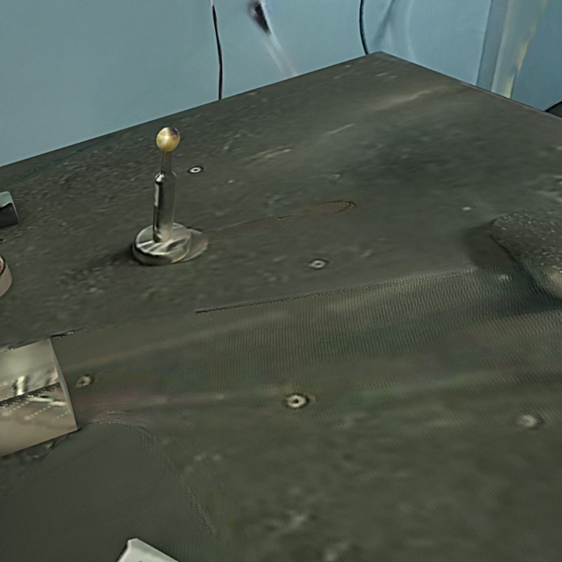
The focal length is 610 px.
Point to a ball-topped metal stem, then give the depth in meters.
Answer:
[164,248], 0.743 meters

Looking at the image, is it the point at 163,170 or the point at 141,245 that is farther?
the point at 141,245

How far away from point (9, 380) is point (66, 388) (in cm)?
6.6

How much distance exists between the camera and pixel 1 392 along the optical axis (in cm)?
50.6

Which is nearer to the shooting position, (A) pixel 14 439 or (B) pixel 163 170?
(A) pixel 14 439

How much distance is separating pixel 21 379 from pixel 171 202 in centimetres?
28.6

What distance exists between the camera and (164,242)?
75.1 cm

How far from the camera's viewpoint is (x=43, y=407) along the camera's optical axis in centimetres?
52.2

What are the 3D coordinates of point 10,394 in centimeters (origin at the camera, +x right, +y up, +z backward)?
(-22.3, -9.4, -50.4)

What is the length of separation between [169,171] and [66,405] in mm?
297

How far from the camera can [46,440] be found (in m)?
0.55

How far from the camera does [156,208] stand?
2.387ft

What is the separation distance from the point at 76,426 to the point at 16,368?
0.248 ft

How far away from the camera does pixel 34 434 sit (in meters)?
0.54

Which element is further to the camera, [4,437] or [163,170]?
[163,170]

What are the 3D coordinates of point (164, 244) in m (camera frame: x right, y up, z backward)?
(-0.142, 0.045, -0.749)

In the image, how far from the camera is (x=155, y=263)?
0.74m

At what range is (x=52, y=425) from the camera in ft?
1.76
